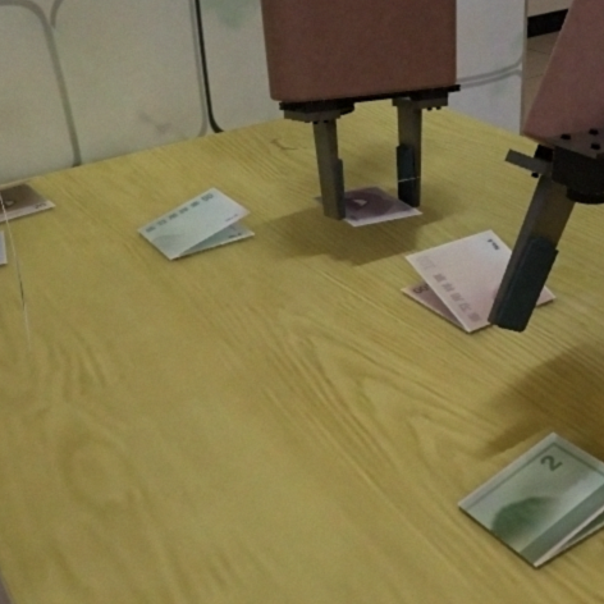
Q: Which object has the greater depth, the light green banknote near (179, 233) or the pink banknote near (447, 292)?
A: light green banknote
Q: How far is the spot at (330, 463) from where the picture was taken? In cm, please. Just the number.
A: 49.3
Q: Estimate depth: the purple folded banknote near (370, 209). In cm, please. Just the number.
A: 70.0
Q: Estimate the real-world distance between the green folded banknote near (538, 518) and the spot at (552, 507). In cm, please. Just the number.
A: 1.0
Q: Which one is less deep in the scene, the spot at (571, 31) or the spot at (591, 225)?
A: spot at (571, 31)
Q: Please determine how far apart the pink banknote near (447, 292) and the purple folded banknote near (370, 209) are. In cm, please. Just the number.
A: 11.4
